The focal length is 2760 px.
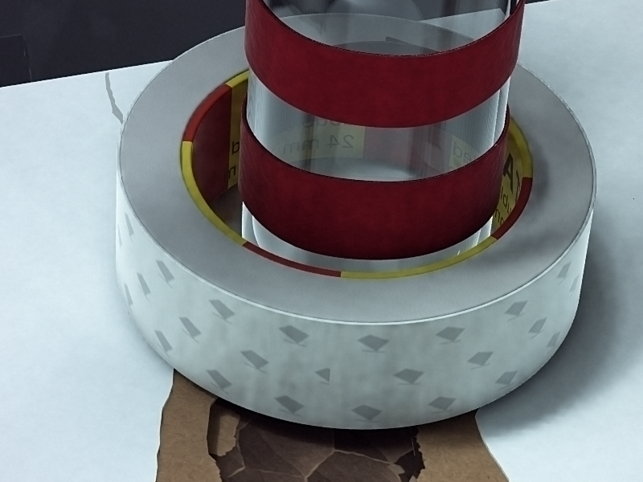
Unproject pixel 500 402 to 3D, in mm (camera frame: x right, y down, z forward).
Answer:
(42, 38, 648)

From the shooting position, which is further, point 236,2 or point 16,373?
point 236,2

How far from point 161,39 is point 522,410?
530mm

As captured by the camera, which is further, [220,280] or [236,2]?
[236,2]

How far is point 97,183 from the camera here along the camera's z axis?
69.8 cm

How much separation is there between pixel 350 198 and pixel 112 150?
105 mm

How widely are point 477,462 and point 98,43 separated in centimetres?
53.8

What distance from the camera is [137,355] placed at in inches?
25.70

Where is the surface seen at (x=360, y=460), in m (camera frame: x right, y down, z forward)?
(0.009, 0.051, 0.638)

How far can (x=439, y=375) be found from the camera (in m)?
0.63

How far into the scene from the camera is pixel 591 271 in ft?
2.24

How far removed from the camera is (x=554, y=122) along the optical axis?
2.201 ft

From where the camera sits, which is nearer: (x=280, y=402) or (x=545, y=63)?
(x=280, y=402)

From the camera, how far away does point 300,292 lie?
62.1cm

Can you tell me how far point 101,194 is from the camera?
2.281 feet

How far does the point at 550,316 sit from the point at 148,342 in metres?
0.10

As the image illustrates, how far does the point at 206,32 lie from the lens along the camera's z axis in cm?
115.3
